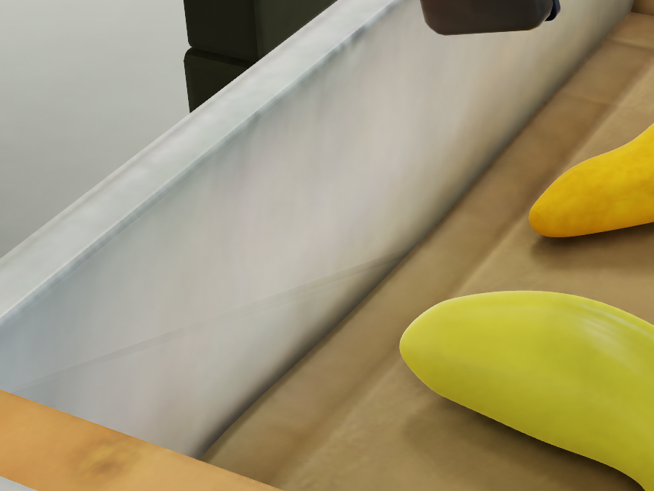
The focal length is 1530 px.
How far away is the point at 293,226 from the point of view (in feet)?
1.09

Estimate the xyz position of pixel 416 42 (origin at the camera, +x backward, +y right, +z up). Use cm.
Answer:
(-36.2, 2.1, 4.8)

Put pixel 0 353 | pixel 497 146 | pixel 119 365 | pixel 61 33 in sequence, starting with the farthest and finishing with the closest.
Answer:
1. pixel 61 33
2. pixel 497 146
3. pixel 119 365
4. pixel 0 353

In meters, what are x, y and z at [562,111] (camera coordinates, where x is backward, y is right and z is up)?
(-0.440, 0.068, 0.039)

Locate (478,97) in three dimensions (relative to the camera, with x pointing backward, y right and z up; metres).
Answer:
(-0.402, 0.040, 0.039)

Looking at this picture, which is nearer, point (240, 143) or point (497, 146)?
point (240, 143)

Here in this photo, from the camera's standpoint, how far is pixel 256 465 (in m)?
0.32

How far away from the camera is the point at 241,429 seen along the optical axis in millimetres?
325

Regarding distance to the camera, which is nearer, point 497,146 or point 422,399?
point 422,399

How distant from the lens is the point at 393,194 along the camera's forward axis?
1.220 feet

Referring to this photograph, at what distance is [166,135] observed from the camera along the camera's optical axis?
0.988ft

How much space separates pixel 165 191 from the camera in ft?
0.94

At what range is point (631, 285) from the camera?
1.228ft

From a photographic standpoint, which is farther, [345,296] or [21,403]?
[345,296]

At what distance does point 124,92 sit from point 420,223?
3.851 ft

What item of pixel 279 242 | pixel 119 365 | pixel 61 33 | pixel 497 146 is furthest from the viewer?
pixel 61 33

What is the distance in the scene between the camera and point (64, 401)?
274 mm

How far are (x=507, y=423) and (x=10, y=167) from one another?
1.16 metres

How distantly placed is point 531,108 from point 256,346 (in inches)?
5.66

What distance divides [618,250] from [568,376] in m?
0.09

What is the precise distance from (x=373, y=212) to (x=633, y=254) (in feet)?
0.23

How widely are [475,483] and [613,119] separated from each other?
6.15 inches

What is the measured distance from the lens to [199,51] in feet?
2.55
